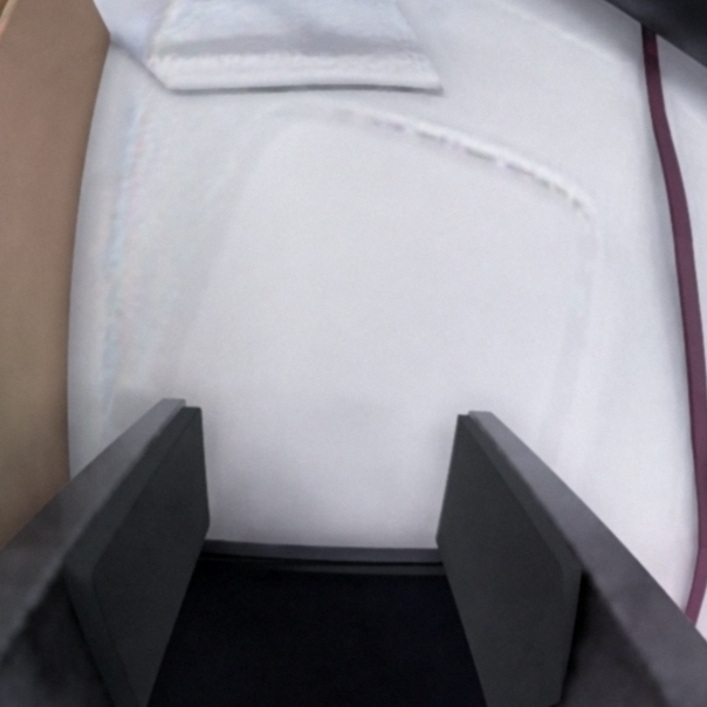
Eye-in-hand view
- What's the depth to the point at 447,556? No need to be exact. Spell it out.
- Seven centimetres.
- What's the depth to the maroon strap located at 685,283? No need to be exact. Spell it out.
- Nine centimetres.
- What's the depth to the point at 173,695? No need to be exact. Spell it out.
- Six centimetres.
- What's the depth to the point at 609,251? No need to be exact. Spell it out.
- Ten centimetres.
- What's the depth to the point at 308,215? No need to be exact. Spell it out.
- Nine centimetres.
